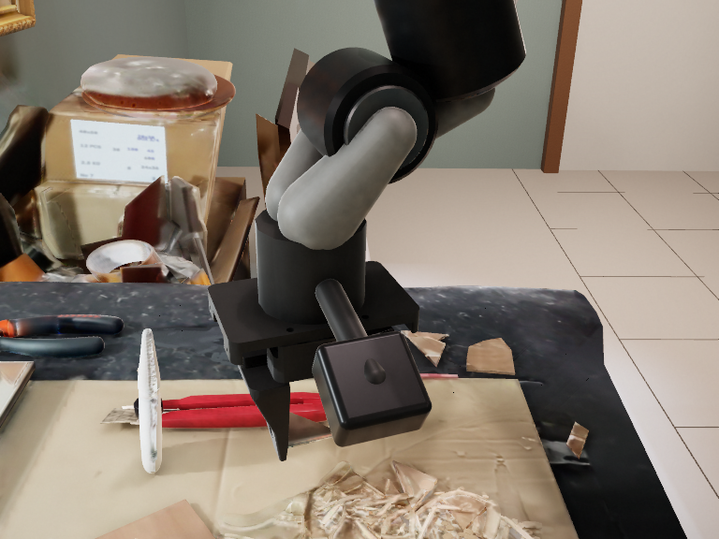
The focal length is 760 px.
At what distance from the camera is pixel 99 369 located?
0.644 metres

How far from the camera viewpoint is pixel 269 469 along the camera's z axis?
0.530 metres

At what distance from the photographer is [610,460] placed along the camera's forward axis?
55.0 cm

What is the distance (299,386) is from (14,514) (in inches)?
8.85

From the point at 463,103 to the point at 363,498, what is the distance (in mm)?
273

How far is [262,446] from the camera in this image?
0.551 meters

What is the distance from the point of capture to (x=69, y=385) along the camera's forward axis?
616mm

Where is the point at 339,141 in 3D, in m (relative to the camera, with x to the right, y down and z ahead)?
(-0.009, -0.058, 0.348)

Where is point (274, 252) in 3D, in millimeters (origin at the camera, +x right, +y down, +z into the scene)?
(-41, -8, 370)

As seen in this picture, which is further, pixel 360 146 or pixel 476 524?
pixel 476 524

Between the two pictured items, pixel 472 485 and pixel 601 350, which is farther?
pixel 601 350

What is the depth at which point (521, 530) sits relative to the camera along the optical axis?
1.556ft

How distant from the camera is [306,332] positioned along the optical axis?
37.7 cm

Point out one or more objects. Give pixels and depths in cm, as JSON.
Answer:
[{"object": "pale wood chip", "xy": [473, 504], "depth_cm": 49.6}, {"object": "whitish tape roll", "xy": [119, 252], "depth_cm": 95.5}]

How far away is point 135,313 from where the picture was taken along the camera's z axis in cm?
72.8

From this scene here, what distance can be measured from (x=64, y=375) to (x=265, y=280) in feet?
1.084

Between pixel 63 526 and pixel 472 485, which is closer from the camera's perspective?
pixel 63 526

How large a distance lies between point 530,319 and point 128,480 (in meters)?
0.398
